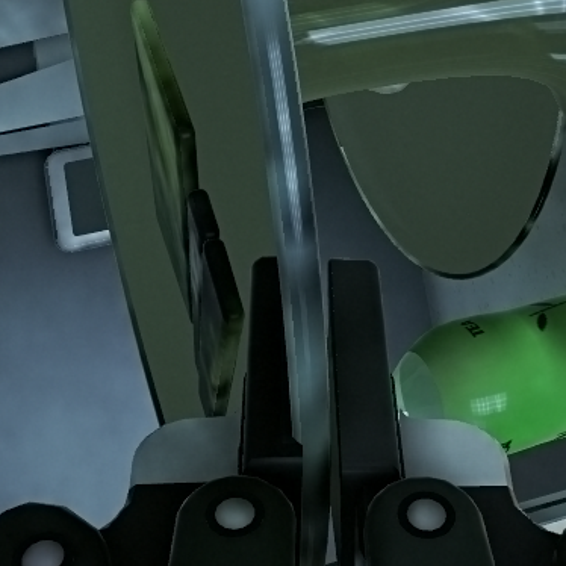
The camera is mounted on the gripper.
Prompt: Depth to the dark green flat panel located at (164, 102), please.
1) 3.2 cm
2) 10.9 cm
3) 20.1 cm
4) 5.9 cm
Response: 3) 20.1 cm

Prompt: Is the camera closer to the dark narrow slab located at (220, 341) than to pixel (300, 152)?
1) Yes
2) No
Response: 2) No

Prompt: I want to know how far pixel (321, 419) is from the camera.
1) 11.6 cm
2) 38.9 cm
3) 71.5 cm
4) 21.2 cm
Response: 1) 11.6 cm

Prompt: Depth of pixel (46, 494) from the viewer?
1) 81.3 cm
2) 57.8 cm
Response: 1) 81.3 cm

Prompt: Distance of the dark green flat panel located at (164, 102) relative to the dark narrow slab located at (220, 341)?
1) 2.4 cm
2) 4.7 cm
Response: 2) 4.7 cm

